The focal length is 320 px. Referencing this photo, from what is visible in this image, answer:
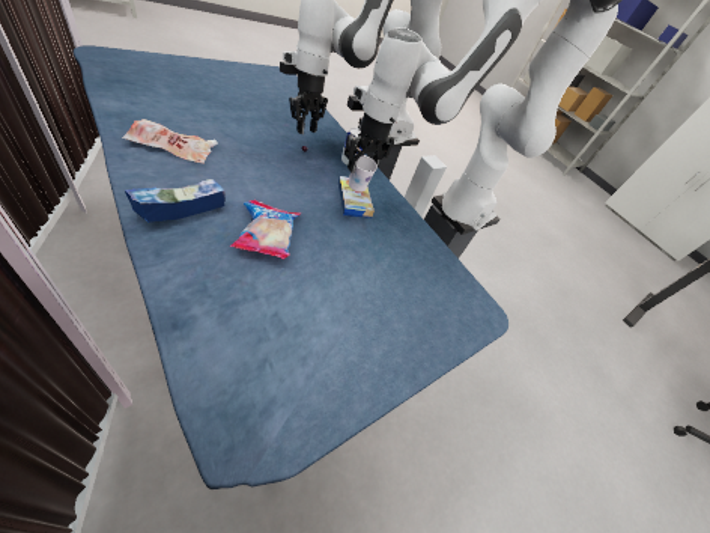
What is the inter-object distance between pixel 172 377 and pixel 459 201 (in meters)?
0.857

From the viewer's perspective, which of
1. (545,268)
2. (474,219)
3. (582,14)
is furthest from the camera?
(545,268)

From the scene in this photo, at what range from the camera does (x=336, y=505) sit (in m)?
1.097

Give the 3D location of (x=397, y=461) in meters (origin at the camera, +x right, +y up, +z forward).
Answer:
(0.166, -0.740, 1.214)

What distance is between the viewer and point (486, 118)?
86.2 centimetres

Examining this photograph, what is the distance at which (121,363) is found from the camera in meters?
1.259

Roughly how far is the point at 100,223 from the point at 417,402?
1622mm

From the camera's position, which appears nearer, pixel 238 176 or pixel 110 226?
pixel 238 176

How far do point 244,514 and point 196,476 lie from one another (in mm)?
191

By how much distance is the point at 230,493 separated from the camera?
1.074 meters

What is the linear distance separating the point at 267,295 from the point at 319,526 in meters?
0.840

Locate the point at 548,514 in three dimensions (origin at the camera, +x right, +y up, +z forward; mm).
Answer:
(767, -985, 1187)

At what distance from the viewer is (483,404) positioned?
1433 mm

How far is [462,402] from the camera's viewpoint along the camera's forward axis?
4.649 ft

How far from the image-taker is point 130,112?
3.309ft

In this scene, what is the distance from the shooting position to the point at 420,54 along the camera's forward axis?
67.6 cm

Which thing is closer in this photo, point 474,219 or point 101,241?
point 474,219
